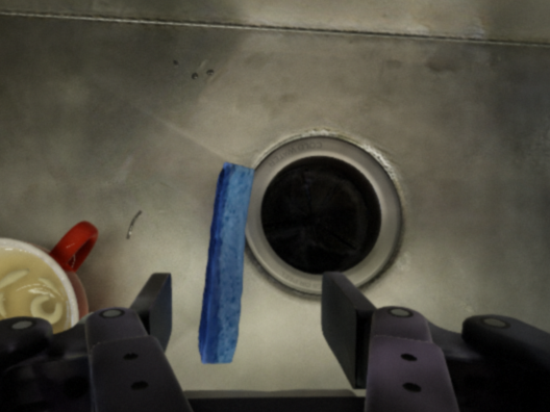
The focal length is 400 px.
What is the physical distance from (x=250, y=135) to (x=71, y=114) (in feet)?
0.438

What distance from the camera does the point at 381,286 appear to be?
0.294 m

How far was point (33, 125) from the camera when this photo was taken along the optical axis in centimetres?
27.4

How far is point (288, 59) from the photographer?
0.993 ft

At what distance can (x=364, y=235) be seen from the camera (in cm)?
32.7

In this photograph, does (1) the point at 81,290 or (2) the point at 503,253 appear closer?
(1) the point at 81,290

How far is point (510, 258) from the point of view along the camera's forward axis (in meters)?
0.303

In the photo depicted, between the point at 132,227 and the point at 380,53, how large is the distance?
0.223 metres

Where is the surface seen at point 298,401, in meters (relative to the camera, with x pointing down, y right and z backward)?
(0.031, 0.003, -0.065)

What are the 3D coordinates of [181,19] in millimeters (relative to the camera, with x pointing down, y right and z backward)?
(-138, -69, -289)

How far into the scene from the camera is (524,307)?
29.8 cm

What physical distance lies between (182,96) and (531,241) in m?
0.271

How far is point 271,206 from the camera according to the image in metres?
0.322

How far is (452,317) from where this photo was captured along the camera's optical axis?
294 millimetres

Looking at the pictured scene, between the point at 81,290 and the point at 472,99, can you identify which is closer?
the point at 81,290

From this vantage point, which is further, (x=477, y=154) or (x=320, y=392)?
(x=477, y=154)

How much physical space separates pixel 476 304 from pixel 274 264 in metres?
0.142
